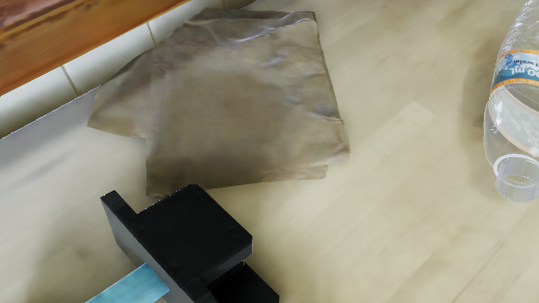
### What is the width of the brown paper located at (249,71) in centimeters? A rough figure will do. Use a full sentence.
The width of the brown paper located at (249,71) is 18 centimetres.

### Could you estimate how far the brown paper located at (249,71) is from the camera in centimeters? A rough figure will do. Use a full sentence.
The brown paper located at (249,71) has a depth from the camera of 39 centimetres.

